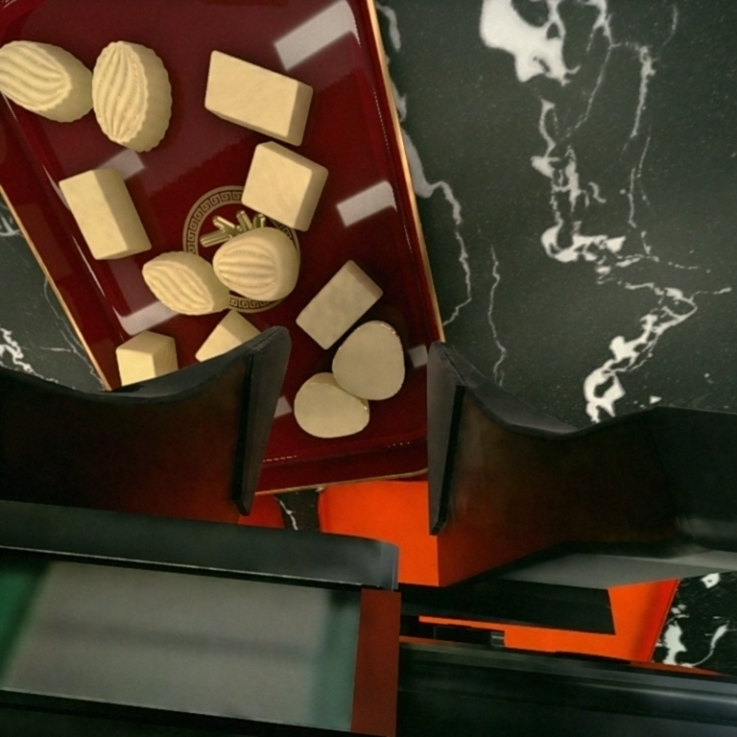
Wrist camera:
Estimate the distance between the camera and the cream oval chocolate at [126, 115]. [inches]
6.1
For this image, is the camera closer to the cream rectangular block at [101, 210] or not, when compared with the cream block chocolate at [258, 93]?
No
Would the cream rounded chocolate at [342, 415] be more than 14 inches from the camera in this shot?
No
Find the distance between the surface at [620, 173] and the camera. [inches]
6.1
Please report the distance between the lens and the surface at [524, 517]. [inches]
2.4
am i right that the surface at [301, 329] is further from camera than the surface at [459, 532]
Yes
